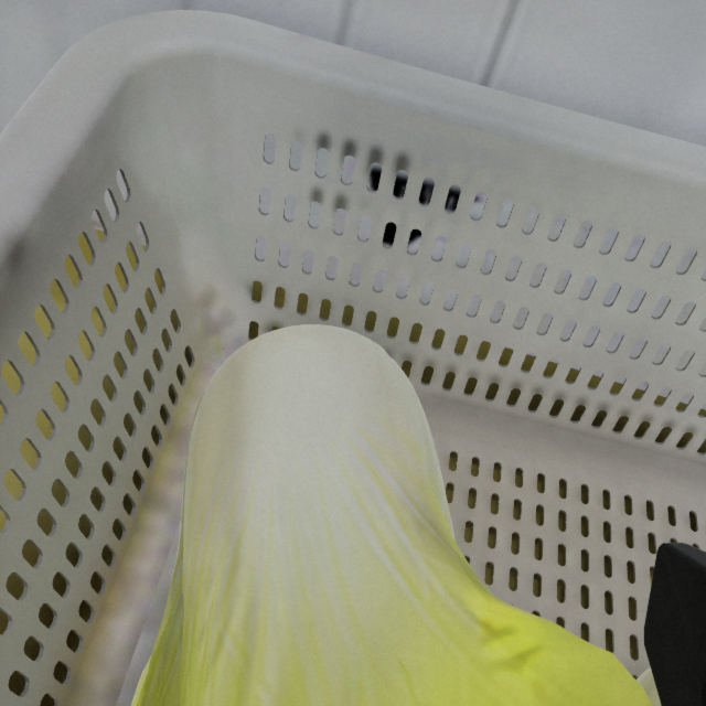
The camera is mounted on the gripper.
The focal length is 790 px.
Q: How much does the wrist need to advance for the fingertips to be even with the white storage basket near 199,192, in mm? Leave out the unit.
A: 150
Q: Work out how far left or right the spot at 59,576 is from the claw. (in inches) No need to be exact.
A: 3 to the left
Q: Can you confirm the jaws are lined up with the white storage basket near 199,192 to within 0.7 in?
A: no
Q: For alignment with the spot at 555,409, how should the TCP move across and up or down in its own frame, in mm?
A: 82 to the right; 65 down
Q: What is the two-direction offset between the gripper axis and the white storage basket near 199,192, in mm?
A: 36 to the left; 20 up
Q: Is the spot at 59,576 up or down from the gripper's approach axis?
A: down
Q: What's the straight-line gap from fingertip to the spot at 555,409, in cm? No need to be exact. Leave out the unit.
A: 21
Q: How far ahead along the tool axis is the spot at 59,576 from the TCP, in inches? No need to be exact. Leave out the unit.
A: 4
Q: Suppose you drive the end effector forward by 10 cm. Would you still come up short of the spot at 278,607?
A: no
